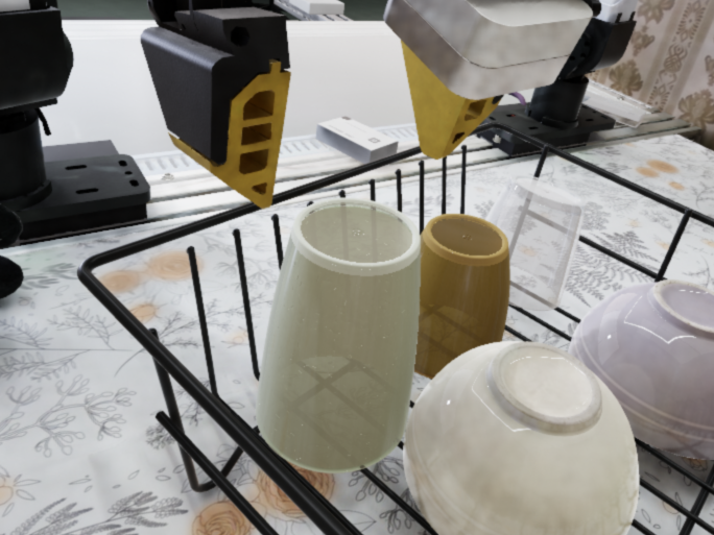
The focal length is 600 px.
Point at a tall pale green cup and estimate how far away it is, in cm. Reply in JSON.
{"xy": [367, 269], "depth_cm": 24.3}
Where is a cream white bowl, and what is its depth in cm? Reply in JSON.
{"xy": [498, 455], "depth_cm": 25.3}
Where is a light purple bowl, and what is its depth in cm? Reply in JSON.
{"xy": [638, 342], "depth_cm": 33.5}
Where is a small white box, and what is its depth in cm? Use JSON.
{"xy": [351, 139], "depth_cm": 64.5}
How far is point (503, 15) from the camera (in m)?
0.14
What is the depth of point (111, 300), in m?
0.23
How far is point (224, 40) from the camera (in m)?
0.17
